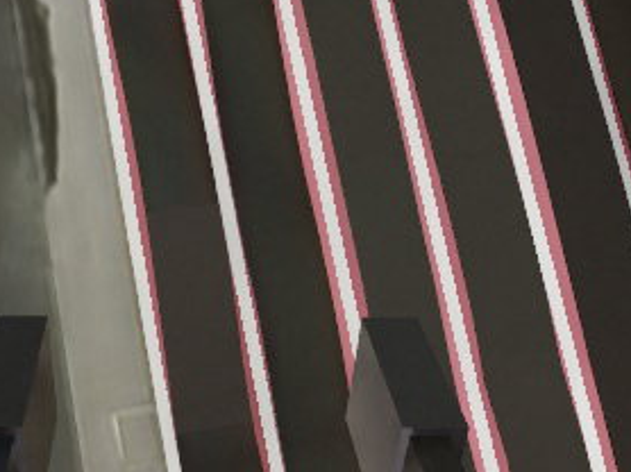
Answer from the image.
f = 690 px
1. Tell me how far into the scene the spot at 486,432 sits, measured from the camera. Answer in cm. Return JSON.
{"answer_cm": 26.0}
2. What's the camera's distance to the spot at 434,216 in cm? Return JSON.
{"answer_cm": 25.6}
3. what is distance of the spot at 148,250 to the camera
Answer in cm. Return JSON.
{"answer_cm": 23.4}
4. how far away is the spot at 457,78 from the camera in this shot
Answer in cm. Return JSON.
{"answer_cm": 25.7}
